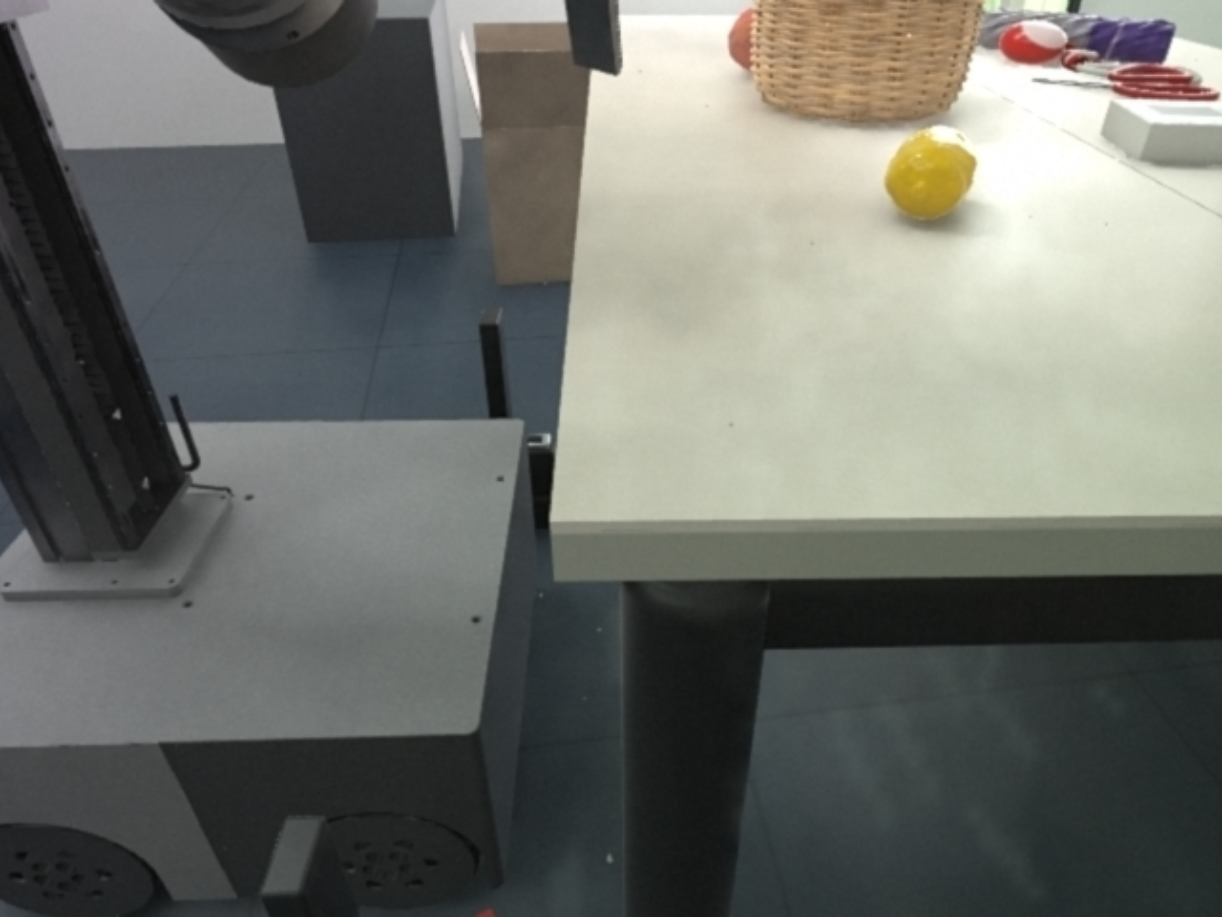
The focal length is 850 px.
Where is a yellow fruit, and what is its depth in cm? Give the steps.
Pixel: (917, 191)
Opposite edges: (897, 207), (966, 138)
Size in pixels = sqrt((966 - 897)^2 + (207 - 138)^2) = 98 px
Physical size: about 6.2 cm
Depth = focal length * physical size / size in pixels = 850 * 6.2 / 98 = 53.8 cm
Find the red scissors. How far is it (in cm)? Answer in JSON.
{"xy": [1171, 79], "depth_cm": 83.1}
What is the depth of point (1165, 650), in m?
1.29
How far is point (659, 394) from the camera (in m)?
0.35
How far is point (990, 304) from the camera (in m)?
0.43
